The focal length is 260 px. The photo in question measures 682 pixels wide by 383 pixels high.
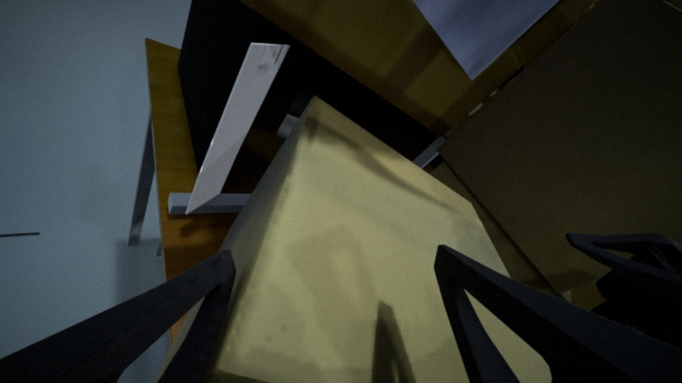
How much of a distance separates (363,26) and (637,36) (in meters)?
0.286

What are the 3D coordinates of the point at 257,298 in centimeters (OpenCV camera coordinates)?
(-3.2, 4.2, 10.0)

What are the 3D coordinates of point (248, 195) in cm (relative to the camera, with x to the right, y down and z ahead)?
(-15.6, 0.6, 43.5)

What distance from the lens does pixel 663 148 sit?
0.264 m

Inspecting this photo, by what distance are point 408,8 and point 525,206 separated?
28.3 centimetres

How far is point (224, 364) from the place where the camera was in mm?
81

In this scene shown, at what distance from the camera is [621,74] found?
0.908ft

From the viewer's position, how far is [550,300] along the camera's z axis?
67mm

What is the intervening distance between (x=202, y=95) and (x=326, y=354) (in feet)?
1.490

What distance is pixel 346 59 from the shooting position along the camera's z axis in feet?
0.853

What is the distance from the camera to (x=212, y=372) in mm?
84

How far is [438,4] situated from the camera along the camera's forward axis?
0.822ft

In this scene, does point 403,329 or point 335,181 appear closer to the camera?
point 403,329

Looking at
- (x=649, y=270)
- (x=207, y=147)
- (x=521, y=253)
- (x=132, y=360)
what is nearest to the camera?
(x=132, y=360)

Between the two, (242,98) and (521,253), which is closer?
(242,98)

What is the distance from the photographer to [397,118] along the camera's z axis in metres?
1.050

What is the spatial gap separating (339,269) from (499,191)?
1.053 ft
